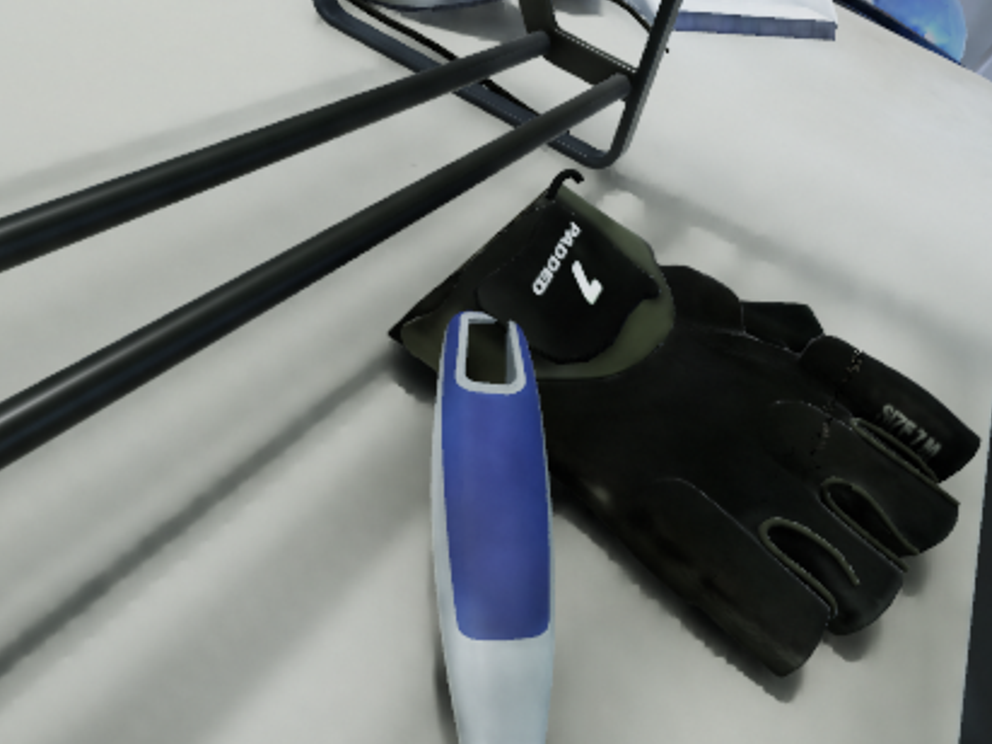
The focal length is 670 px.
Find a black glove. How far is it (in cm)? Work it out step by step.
Pixel: (795, 477)
Endpoints: (494, 236), (902, 576)
Size in pixels = √((902 - 494)² + (576 - 236)²) = 531 px
Real size ≈ 14.7 cm
Distance = focal length × real size / size in pixels = 670 × 14.7 / 531 = 18.5 cm
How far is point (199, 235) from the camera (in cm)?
21.6
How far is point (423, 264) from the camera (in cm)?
23.9
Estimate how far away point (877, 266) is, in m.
0.341
